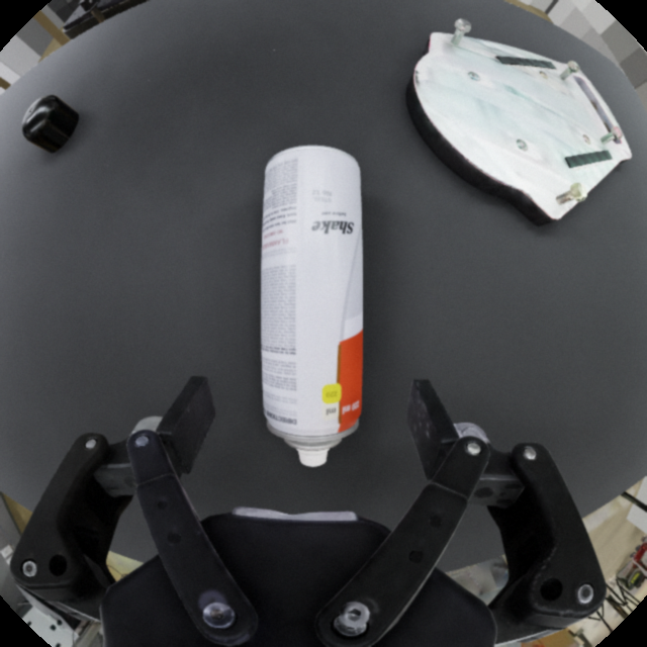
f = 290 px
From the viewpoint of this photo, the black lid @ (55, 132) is 14.9 centimetres away.
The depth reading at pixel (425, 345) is 17.9 centimetres.
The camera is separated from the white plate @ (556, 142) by 15.0 centimetres.
